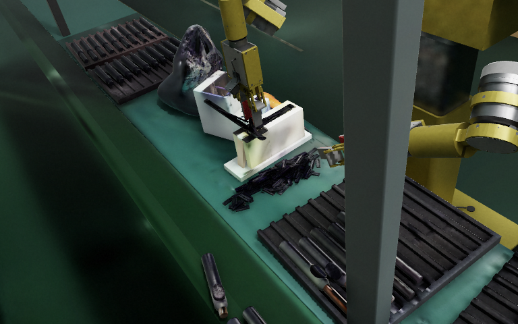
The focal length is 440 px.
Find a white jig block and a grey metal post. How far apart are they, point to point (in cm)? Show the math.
White jig block: pixel (291, 123), depth ≈ 116.0 cm
Grey metal post: pixel (375, 60), depth ≈ 33.2 cm
Gap across the image ≈ 2.4 cm
Depth gap = 116.0 - 33.2 = 82.8 cm
Straight-line distance = √(gap across the image² + depth gap²) = √(2.4² + 82.8²) = 82.8 cm
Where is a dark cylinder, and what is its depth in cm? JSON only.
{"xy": [152, 52], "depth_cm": 171.3}
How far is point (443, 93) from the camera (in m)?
1.09
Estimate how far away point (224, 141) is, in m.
1.27
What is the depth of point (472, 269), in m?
0.85
